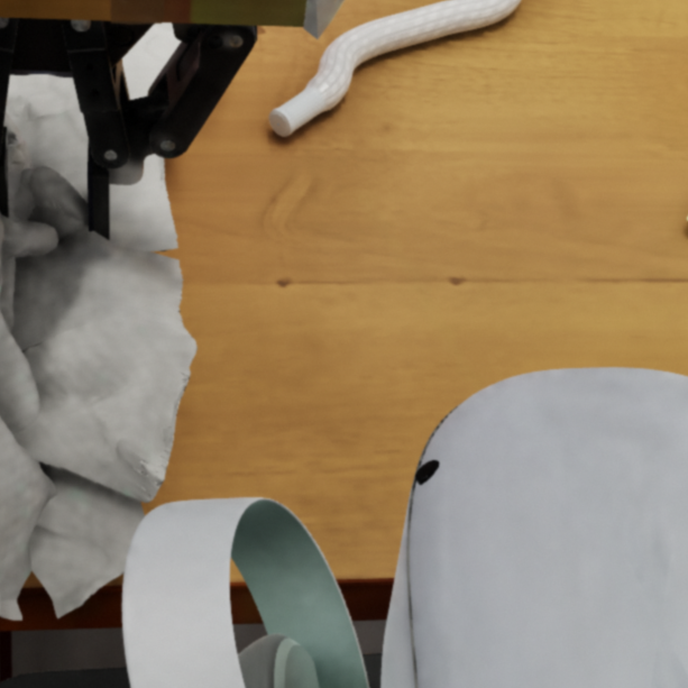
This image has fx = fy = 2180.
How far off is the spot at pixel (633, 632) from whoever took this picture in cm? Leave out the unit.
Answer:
40.6
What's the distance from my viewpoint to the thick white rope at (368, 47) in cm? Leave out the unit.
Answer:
90.9
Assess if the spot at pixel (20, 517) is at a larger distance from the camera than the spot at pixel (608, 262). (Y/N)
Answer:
N.
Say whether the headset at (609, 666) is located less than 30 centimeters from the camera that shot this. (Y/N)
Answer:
N.
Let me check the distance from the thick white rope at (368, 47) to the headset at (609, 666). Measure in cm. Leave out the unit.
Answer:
54.2
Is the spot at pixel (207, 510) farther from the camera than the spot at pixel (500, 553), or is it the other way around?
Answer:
spot at pixel (207, 510)
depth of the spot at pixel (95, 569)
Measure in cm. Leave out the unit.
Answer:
69.3
